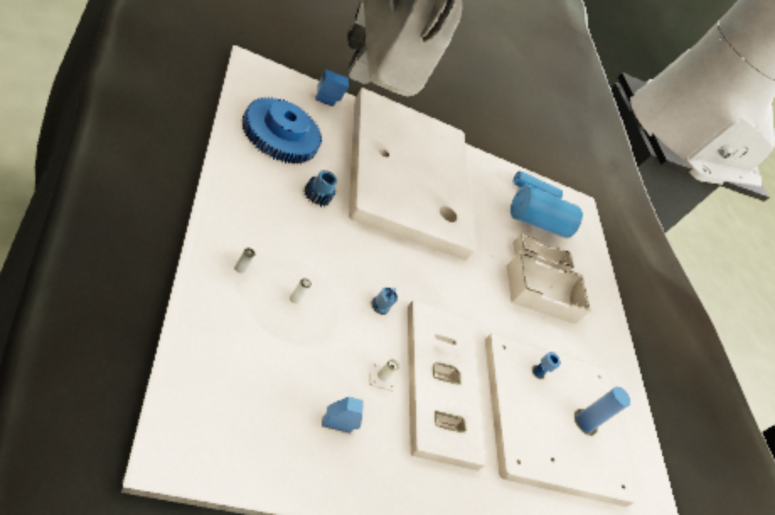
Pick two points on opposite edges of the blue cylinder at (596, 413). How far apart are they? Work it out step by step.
Physical span ≈ 4.4 cm
Endpoints: (579, 426), (628, 392)
Span in the image = √((628 − 579)² + (426 − 392)²) = 60 px
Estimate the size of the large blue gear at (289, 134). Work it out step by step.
Physical span ≈ 6.1 cm
Endpoints: (244, 112), (318, 148)
Span in the image = √((318 − 244)² + (148 − 112)²) = 82 px
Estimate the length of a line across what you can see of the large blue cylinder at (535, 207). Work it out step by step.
Physical span ≈ 6.5 cm
Endpoints: (512, 198), (579, 225)
Span in the image = √((579 − 512)² + (225 − 198)²) = 72 px
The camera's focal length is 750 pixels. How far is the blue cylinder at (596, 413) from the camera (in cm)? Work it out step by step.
Distance = focal length × physical span / span in the image = 750 × 4.4 / 60 = 55.0 cm
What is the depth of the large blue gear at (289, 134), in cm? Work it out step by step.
Distance = focal length × physical span / span in the image = 750 × 6.1 / 82 = 55.8 cm
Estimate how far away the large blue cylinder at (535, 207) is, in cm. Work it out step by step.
Distance = focal length × physical span / span in the image = 750 × 6.5 / 72 = 67.7 cm
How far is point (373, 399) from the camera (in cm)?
47.1
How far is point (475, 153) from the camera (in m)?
0.71
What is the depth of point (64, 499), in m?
0.35
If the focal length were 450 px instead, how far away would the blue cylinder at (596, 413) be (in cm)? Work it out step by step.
Distance = focal length × physical span / span in the image = 450 × 4.4 / 60 = 33.0 cm
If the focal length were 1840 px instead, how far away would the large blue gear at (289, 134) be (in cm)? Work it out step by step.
Distance = focal length × physical span / span in the image = 1840 × 6.1 / 82 = 136.9 cm
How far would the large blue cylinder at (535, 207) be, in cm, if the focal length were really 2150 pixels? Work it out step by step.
Distance = focal length × physical span / span in the image = 2150 × 6.5 / 72 = 194.1 cm
